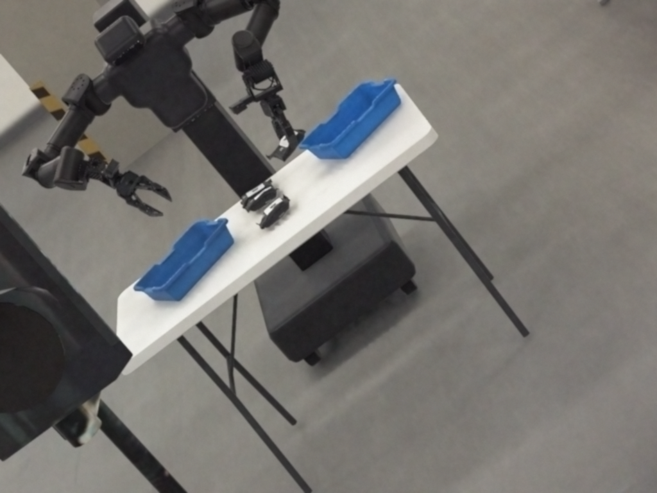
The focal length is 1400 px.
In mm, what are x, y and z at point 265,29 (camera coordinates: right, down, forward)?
(-195, -674, 4369)

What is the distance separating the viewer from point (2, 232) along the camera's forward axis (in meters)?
2.712

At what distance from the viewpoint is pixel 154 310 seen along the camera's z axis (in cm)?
437.6

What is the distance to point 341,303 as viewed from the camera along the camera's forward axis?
5022 mm

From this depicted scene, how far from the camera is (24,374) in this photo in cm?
277.1

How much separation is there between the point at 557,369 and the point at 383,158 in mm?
803

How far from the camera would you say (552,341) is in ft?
13.997

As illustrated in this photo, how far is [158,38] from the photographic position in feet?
15.144

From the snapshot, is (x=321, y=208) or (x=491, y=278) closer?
(x=321, y=208)

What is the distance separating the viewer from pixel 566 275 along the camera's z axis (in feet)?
14.840

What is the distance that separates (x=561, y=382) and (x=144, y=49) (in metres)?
1.744

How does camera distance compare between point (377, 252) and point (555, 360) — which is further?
point (377, 252)

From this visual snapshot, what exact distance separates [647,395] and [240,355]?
2.329 meters

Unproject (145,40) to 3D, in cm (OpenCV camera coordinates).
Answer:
(-59.8, -67.1, 458.0)

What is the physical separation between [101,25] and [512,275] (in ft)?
5.360

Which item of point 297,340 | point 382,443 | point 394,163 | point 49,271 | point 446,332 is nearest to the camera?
point 49,271

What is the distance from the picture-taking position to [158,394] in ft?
19.616

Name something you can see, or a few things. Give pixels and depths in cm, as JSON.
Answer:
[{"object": "blue bin", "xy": [196, 257], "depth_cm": 428.6}, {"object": "black packet", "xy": [283, 155], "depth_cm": 432.8}]
